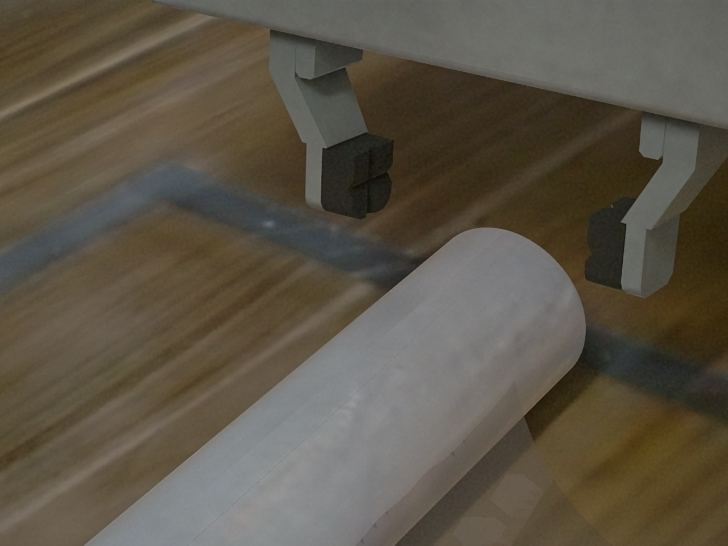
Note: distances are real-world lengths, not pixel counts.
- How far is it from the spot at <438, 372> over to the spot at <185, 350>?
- About 108 millimeters
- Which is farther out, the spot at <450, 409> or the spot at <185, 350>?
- The spot at <185, 350>
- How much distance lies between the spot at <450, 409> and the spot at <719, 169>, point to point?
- About 193 millimeters
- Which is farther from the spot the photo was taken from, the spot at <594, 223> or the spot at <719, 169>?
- The spot at <719, 169>
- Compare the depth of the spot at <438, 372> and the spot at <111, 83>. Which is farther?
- The spot at <111, 83>
